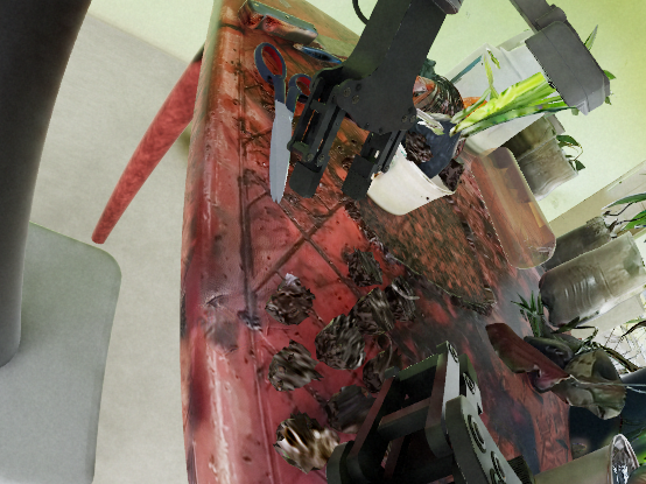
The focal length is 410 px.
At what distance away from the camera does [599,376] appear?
39.9cm

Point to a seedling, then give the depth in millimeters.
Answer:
[494, 113], 360 millimeters

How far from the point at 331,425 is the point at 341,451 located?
0.200m

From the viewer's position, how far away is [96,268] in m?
0.714

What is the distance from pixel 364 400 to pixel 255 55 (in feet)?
1.126

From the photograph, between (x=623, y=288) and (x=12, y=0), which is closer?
(x=12, y=0)

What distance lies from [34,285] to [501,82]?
2.894 ft

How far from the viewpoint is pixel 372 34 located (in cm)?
23.2

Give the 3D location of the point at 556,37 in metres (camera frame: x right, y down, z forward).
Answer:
(0.109, -0.099, 0.159)

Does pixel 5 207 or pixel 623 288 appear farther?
pixel 623 288

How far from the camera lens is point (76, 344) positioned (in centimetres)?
62.1

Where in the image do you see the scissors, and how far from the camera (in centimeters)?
[280,127], 36.4 centimeters

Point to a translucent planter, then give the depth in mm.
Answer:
[609,287], 525 mm

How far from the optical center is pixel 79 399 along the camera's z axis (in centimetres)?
57.9

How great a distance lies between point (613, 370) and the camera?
1.298 feet

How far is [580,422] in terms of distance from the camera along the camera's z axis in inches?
18.45

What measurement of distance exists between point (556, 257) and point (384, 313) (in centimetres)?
54.9

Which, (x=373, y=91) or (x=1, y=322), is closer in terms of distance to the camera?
(x=373, y=91)

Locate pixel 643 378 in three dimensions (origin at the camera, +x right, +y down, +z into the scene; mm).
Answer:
(443, 190, 433)

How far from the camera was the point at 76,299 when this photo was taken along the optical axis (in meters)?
0.659
